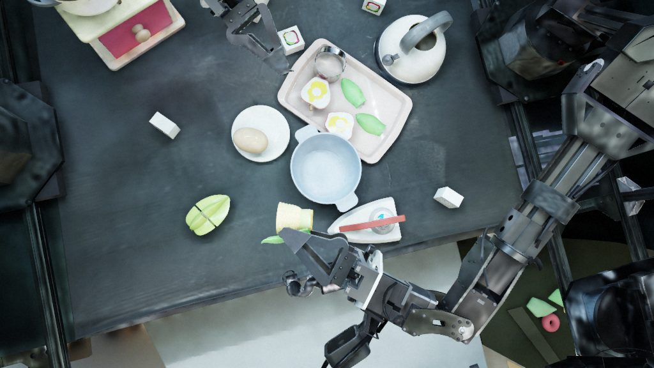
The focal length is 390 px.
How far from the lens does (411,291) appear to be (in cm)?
44.8

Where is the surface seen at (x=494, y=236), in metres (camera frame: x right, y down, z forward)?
(0.187, 0.058, 0.440)

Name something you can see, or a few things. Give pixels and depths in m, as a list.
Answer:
- long board [518,318]: 0.985 m
- blue pot [325,171]: 0.701 m
- green toy [212,203]: 0.641 m
- green husk [376,129]: 0.716 m
- white kettle [403,58]: 0.691 m
- toy iron [382,213]: 0.675 m

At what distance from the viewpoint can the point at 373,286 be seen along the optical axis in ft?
1.280

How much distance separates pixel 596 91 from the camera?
394 millimetres

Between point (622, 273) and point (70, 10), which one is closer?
point (70, 10)

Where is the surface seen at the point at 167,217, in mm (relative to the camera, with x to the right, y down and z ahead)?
(-266, 56, 656)

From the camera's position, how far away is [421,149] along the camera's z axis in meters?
0.736

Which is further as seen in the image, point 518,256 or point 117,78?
point 117,78

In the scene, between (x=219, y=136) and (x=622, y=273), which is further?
(x=622, y=273)

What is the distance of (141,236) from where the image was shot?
0.646 metres

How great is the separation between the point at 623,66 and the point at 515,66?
36.4cm

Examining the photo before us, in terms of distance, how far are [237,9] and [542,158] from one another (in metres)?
0.644

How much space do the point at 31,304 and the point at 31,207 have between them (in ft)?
0.493

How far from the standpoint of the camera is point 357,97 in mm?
716

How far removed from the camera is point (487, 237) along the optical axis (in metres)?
0.470

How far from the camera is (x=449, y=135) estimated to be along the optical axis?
2.453ft

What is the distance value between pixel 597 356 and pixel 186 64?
0.744m
